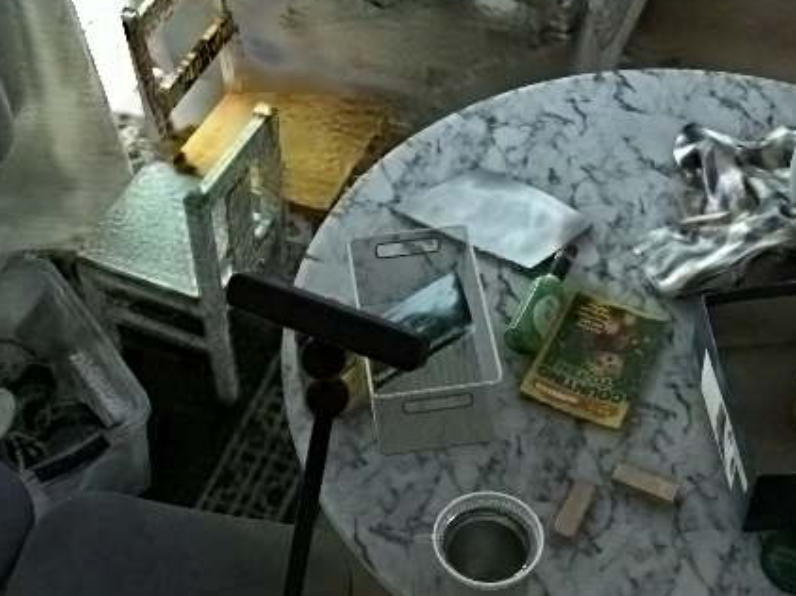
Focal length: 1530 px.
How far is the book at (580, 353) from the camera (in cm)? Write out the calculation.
Physical size ≈ 13.2 cm
Edges: (545, 338), (641, 380)
Size in the image = sqrt((641 - 545)^2 + (380 - 338)^2) = 105 px
Depth = focal length * physical size / size in the image = 1530 * 13.2 / 105 = 192.3 cm
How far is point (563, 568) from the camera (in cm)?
175.1
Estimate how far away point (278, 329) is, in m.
2.965
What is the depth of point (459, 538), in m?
1.677
